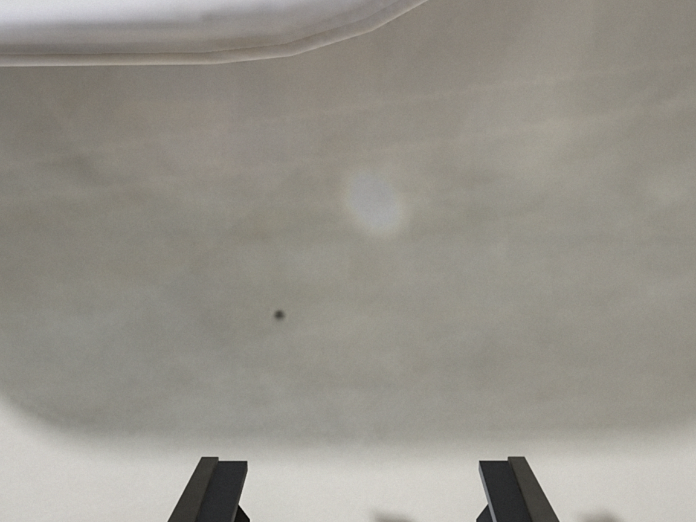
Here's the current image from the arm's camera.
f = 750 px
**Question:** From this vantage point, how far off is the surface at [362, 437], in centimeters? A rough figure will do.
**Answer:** 26 cm

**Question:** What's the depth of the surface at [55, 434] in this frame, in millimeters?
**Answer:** 261 mm

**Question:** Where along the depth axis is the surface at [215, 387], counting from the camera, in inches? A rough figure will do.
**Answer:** 10 in

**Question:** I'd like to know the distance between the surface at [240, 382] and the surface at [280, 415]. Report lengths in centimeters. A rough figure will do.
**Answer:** 2 cm

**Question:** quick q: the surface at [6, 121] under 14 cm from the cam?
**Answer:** No

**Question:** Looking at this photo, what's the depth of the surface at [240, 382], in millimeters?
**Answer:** 251 mm

